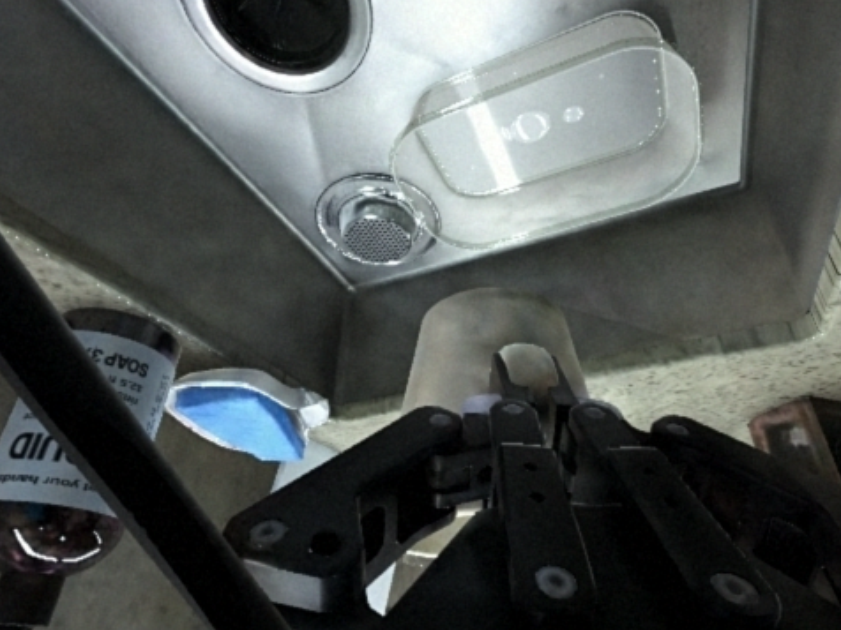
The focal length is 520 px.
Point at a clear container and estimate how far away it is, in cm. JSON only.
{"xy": [518, 152], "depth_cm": 40.6}
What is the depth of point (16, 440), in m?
0.275
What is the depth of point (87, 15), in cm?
31.8
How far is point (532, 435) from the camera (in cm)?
11.6
